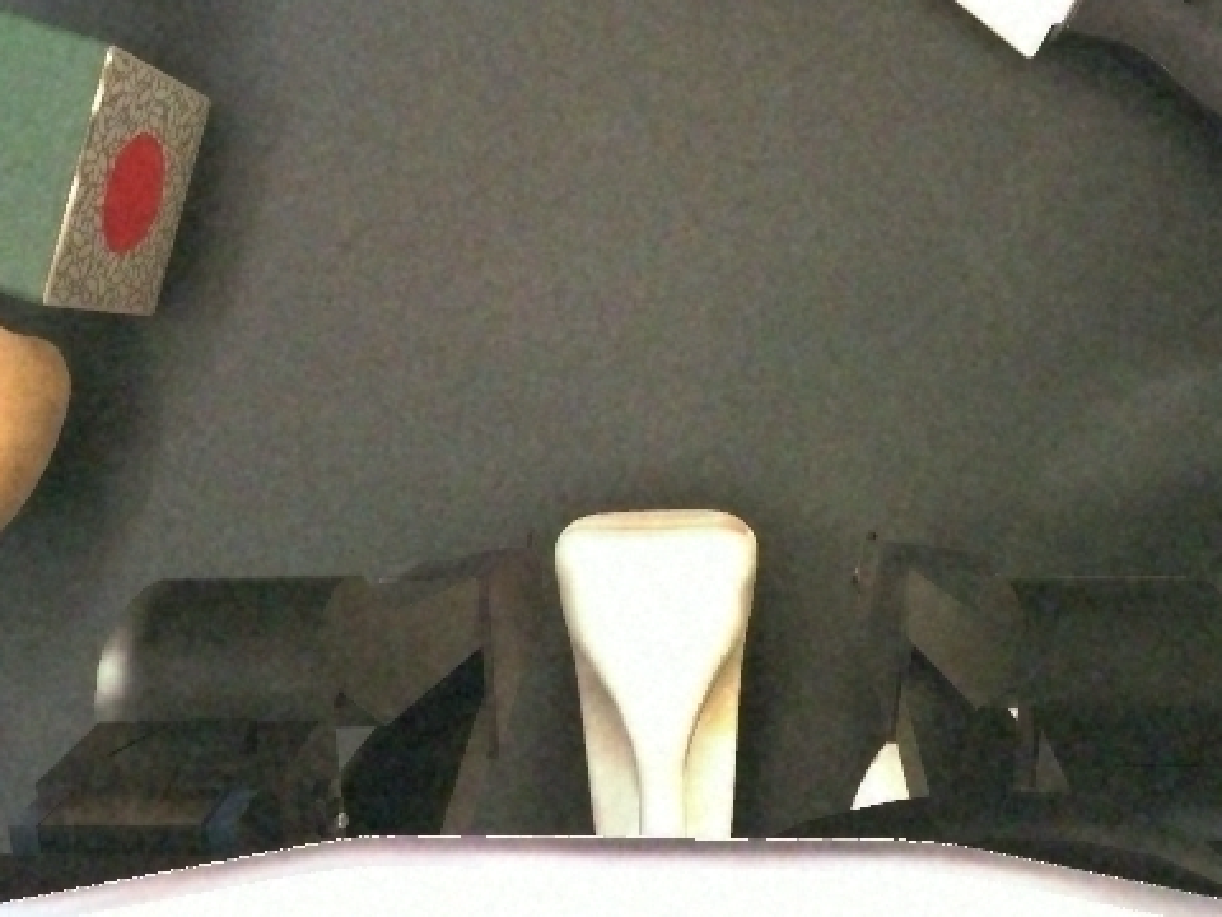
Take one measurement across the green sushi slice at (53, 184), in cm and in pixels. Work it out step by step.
True size ≈ 3.7 cm
Opposite edges: (22, 300), (94, 38)
Apparent size = √((94 - 22)² + (300 - 38)²) = 272 px
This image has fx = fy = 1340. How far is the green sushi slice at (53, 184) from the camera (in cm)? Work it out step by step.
Depth = focal length · true size / apparent size = 1340 · 3.7 / 272 = 18.2 cm
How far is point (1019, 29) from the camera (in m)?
0.21
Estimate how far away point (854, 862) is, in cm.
7.5
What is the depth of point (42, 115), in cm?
18.3
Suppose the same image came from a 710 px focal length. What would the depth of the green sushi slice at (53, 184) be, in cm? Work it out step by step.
Depth = focal length · true size / apparent size = 710 · 3.7 / 272 = 9.7 cm
